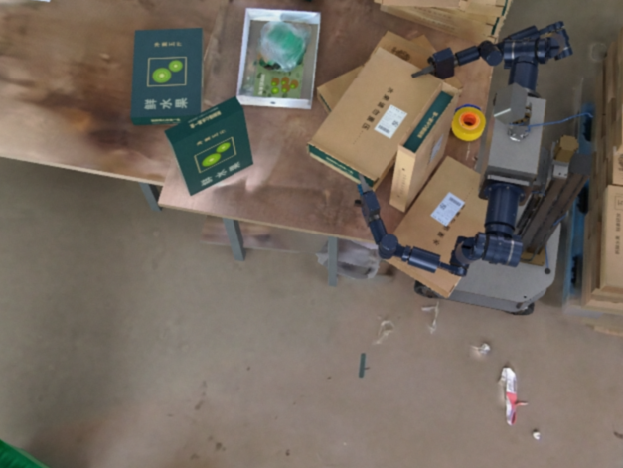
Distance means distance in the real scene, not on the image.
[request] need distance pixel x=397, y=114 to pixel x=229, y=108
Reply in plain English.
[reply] They're about 68 centimeters apart.
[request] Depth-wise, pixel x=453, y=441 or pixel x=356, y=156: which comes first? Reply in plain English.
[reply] I'd say pixel x=356, y=156.
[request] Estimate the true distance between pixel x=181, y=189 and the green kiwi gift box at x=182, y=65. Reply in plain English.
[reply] About 56 centimeters.
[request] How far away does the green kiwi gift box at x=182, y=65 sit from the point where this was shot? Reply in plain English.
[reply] Close to 360 centimeters.
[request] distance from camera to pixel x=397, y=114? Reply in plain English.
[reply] Estimated at 330 centimeters.
